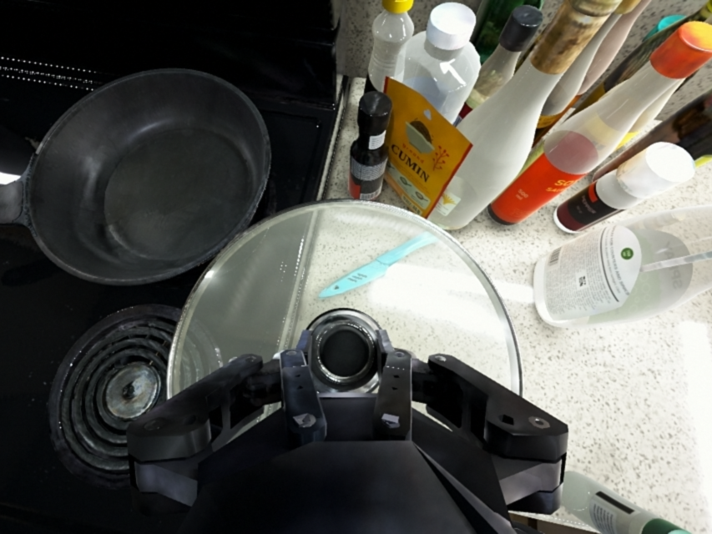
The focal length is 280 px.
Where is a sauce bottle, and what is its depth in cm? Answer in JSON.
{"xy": [576, 158], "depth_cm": 27.9}
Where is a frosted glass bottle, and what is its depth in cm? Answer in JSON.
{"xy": [548, 60], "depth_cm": 20.4}
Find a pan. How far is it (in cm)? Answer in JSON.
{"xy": [194, 136], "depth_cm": 37.8}
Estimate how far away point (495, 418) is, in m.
0.089
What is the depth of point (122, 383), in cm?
30.3
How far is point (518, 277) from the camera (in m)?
0.397
